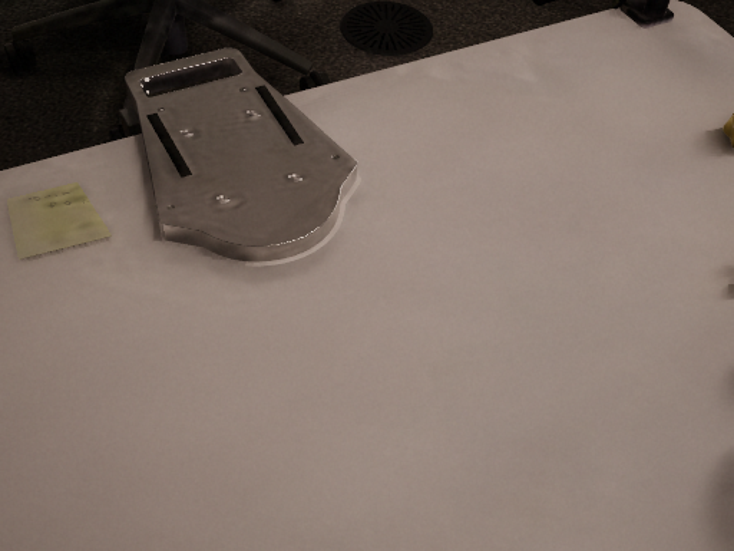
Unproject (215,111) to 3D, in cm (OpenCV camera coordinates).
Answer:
(-14.7, -15.9, 89.4)

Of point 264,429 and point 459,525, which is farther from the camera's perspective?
point 264,429

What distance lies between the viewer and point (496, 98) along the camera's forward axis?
0.96 meters

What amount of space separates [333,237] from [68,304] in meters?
0.23

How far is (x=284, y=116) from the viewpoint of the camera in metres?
0.89

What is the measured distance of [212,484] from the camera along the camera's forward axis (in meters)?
0.66

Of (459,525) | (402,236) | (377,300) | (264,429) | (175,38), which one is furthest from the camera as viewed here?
(175,38)

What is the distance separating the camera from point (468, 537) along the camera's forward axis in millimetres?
640

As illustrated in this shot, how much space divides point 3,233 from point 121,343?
167 millimetres

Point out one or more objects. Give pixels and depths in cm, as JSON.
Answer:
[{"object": "yellow sticky note", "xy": [42, 227], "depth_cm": 80.7}, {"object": "gray metal plate", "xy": [212, 191], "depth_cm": 82.1}, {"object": "chair", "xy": [161, 25], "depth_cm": 184.2}]

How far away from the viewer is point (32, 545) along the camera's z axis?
0.62m

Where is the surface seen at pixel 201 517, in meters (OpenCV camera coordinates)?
(-0.115, 0.168, 0.639)

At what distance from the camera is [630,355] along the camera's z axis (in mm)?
751

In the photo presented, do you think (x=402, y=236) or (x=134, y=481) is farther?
(x=402, y=236)

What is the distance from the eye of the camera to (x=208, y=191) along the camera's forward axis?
2.692ft

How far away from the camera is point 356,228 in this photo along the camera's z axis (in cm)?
82.9

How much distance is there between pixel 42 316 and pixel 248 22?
4.942ft

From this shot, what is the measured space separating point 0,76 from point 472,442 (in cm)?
161.1
